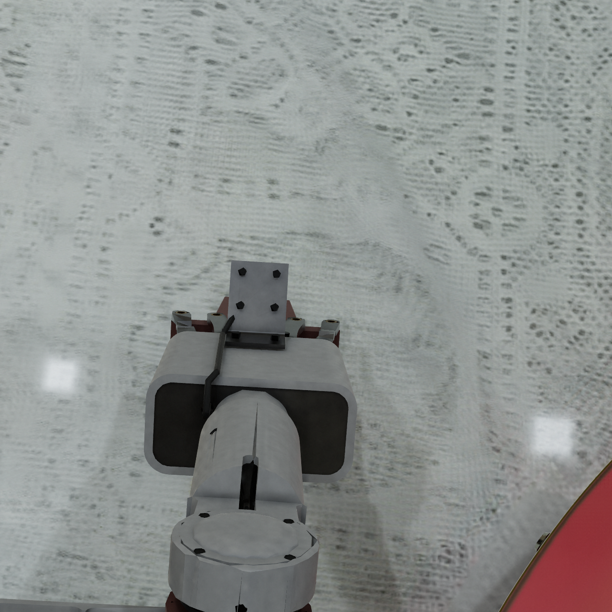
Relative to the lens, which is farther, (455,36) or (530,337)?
(455,36)

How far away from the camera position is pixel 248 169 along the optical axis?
74.5 centimetres

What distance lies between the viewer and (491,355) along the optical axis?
0.707 meters

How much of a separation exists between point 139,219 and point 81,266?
0.046 m

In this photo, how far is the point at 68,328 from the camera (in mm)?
697

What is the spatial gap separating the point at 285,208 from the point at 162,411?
0.267 m

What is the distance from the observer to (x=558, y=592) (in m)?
0.536

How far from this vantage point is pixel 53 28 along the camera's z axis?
0.776 m

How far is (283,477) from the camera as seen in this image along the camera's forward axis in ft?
1.313

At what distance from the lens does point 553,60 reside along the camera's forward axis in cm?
79.1

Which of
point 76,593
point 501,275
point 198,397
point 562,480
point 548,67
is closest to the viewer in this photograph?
point 198,397

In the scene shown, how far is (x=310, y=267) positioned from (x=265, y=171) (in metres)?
0.070

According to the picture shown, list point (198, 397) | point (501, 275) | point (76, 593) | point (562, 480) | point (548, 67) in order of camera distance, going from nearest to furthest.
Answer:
point (198, 397)
point (76, 593)
point (562, 480)
point (501, 275)
point (548, 67)

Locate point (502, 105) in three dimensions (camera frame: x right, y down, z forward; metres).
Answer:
(0.127, -0.129, 0.775)

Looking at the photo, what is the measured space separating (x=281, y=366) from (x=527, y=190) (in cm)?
29.7

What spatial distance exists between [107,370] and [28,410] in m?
0.049

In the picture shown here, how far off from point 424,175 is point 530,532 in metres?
0.229

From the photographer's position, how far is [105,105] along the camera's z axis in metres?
0.756

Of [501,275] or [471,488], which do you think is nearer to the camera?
[471,488]

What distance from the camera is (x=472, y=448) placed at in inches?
26.95

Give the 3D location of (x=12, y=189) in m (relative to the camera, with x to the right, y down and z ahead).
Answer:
(-0.178, -0.071, 0.729)

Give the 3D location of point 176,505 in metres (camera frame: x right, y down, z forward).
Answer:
(-0.071, 0.110, 0.661)
